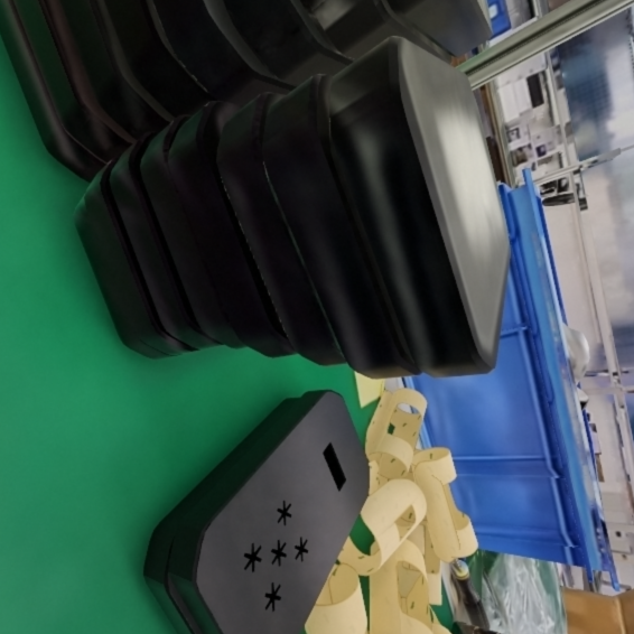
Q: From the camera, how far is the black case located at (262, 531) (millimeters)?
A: 175 millimeters
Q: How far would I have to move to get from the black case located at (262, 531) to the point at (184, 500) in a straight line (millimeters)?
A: 44 millimeters
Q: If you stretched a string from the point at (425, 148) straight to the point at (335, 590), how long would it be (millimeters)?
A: 288 millimeters
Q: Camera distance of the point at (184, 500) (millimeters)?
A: 181 millimeters
